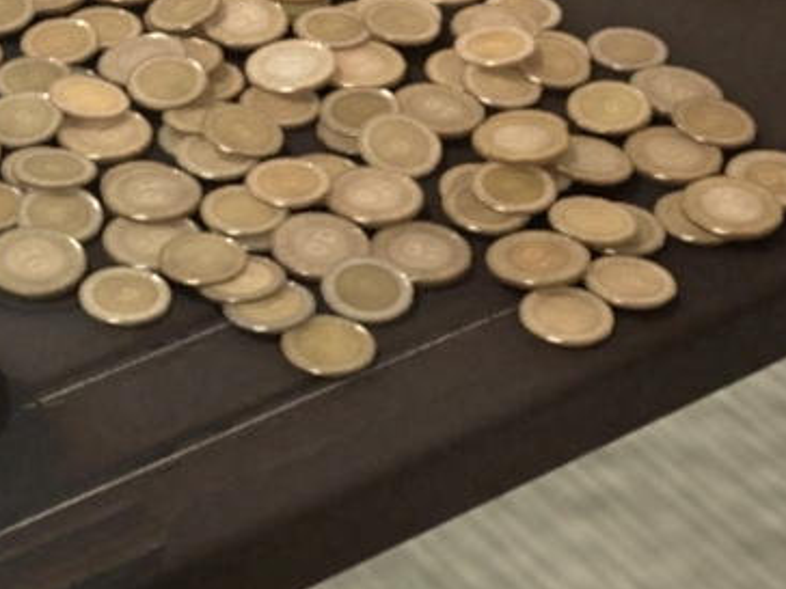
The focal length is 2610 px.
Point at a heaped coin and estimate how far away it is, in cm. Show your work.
Position in the image: (303, 177)
Edge pixels: (246, 188), (329, 178)
Size in the image = sqrt((329 - 246)^2 + (188 - 178)^2) = 84 px
True size: about 2.4 cm
Depth = focal length * true size / size in the image = 2610 * 2.4 / 84 = 74.6 cm
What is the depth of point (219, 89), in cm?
77.7
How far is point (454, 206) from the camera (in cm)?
72.3
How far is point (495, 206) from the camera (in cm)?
72.0
